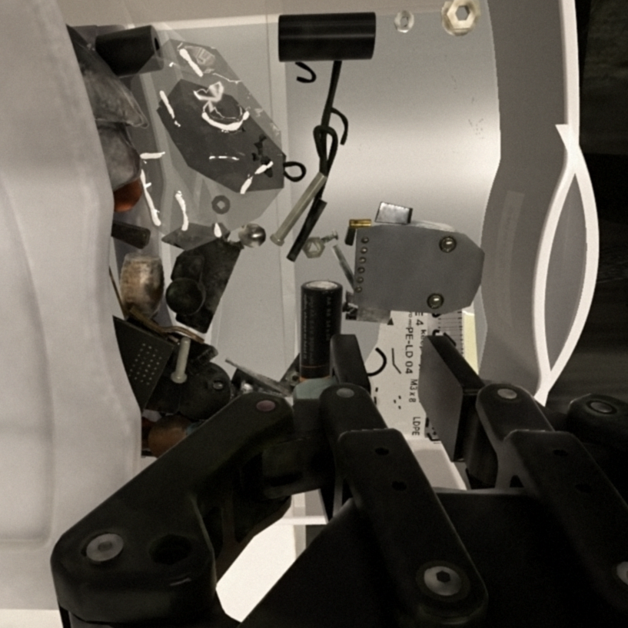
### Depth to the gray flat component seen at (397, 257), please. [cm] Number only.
16.6

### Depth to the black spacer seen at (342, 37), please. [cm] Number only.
15.1

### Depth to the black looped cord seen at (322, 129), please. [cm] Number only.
16.5

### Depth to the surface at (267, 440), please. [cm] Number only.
10.7

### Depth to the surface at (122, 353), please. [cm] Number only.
17.2

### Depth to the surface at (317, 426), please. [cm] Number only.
11.7

